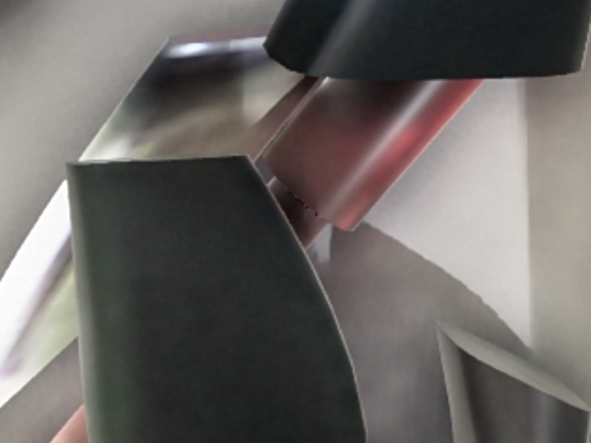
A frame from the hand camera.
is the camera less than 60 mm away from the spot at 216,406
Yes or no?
No.
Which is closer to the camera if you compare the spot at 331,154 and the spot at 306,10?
The spot at 306,10.
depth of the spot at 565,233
About 108 mm.
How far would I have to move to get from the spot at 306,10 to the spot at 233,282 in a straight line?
About 24 mm.
